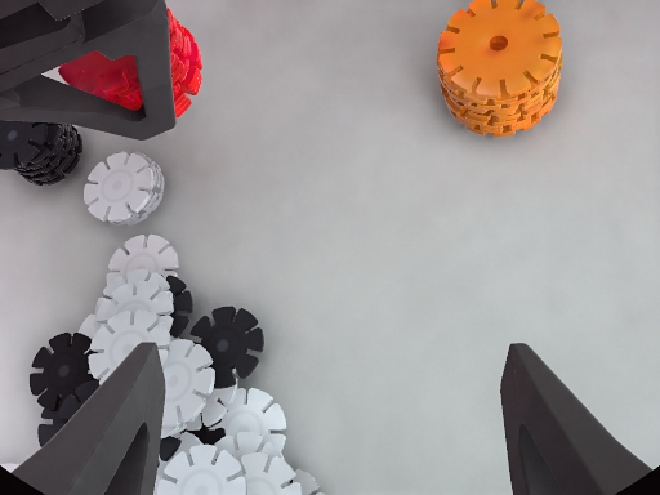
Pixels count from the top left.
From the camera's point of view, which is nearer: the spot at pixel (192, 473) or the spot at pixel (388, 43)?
spot at pixel (192, 473)
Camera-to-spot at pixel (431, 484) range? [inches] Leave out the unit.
9.5
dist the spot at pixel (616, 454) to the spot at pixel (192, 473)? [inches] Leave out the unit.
7.0
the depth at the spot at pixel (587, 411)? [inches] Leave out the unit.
4.5
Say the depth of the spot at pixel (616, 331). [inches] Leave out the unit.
9.6
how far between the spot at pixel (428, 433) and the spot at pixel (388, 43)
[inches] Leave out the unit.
6.5
